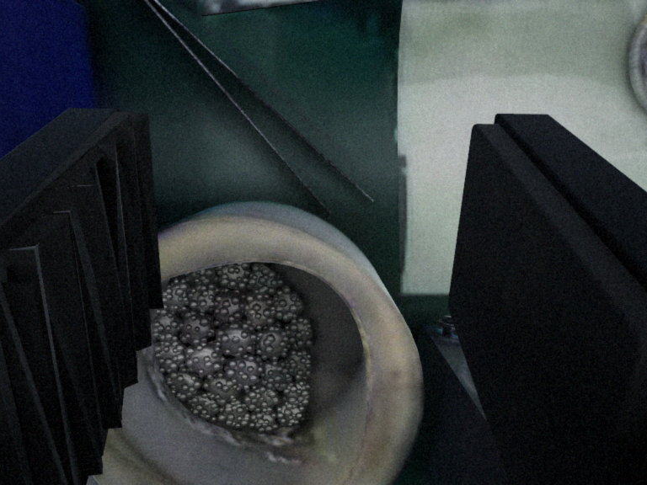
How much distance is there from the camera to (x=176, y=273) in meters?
0.179

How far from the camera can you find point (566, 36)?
22.6 centimetres

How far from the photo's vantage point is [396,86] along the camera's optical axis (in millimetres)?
227

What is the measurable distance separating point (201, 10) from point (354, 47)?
0.054m

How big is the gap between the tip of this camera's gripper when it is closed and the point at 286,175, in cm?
14.7

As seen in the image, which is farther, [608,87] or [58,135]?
[608,87]

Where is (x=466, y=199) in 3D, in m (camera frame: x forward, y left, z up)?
(0.082, -0.018, 0.005)

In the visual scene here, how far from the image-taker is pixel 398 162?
0.231 meters

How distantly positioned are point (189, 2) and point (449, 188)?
0.369 feet

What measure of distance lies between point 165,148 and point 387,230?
0.086 meters

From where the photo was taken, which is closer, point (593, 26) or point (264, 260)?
point (264, 260)

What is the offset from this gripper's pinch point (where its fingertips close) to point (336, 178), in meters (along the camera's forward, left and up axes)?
(0.146, -0.007, 0.020)

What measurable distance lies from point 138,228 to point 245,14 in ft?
0.540

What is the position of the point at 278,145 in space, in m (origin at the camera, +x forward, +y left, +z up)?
(0.229, 0.016, 0.035)

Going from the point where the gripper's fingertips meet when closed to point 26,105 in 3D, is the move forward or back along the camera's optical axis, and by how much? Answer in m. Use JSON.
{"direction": "forward", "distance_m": 0.082}

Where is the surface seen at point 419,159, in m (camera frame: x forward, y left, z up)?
(0.231, -0.034, 0.030)

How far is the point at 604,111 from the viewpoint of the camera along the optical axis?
23.1 cm

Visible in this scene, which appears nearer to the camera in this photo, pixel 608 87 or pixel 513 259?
pixel 513 259

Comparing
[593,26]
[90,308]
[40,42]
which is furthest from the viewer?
[593,26]

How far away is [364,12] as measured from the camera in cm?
22.3

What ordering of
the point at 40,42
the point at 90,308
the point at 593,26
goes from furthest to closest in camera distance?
the point at 593,26
the point at 40,42
the point at 90,308

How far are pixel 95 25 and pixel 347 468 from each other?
17.0 cm

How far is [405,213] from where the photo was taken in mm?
234

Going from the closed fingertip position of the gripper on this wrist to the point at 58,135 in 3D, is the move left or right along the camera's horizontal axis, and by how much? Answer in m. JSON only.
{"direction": "left", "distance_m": 0.026}

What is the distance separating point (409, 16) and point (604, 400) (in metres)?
0.200

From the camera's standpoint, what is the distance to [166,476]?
0.190 metres

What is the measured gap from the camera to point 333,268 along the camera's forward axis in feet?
0.587
